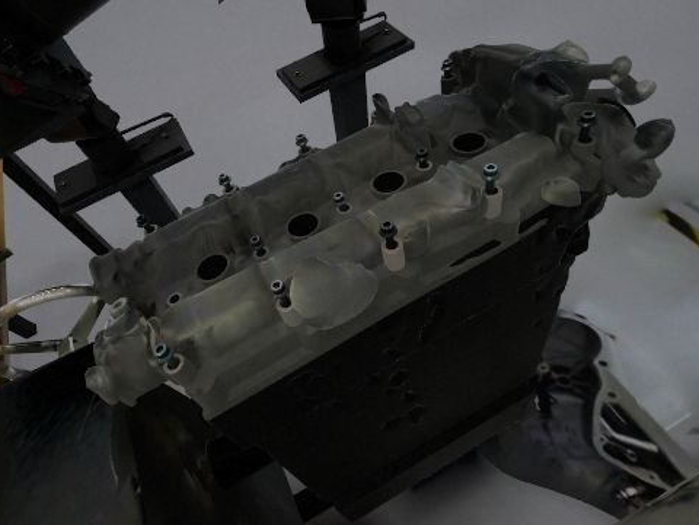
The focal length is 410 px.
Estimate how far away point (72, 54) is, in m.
0.24
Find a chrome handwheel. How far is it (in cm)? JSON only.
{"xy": [91, 318], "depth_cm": 47.9}
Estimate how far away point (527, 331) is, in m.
0.47
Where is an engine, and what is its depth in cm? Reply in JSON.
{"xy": [415, 344], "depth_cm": 35.3}
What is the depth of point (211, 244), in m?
0.35
